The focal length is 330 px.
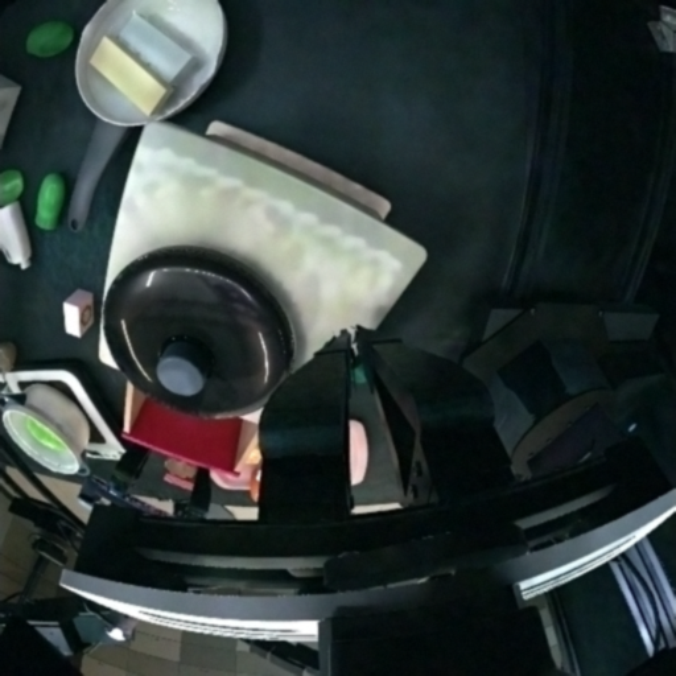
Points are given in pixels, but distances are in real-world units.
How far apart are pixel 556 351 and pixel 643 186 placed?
0.732 ft

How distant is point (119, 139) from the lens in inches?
6.72

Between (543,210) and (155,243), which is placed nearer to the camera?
(155,243)

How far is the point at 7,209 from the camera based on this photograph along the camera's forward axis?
0.595 ft

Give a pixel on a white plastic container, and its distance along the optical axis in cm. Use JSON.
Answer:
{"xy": [13, 227], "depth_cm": 19.4}

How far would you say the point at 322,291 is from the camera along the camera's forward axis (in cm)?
16.5

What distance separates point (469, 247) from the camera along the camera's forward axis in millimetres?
268

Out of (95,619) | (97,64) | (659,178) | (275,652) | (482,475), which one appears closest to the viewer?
(482,475)

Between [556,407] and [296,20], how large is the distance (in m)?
0.353

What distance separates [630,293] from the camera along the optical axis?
28.5cm

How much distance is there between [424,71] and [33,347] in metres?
0.505

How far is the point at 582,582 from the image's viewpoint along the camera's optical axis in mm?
299

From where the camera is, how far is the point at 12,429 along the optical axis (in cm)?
26.3

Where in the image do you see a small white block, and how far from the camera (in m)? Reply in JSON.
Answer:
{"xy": [73, 314], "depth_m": 0.245}

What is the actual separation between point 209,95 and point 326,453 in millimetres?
248

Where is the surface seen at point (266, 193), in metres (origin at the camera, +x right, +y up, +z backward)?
(-0.032, 0.064, -0.135)

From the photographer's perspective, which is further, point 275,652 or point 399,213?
point 275,652

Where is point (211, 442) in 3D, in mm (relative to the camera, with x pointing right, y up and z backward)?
(-118, -98, -286)

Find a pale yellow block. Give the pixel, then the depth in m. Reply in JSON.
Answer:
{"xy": [155, 93], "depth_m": 0.157}

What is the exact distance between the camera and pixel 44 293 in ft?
0.847

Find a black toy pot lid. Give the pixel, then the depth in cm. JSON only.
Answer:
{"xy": [173, 339], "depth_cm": 15.3}
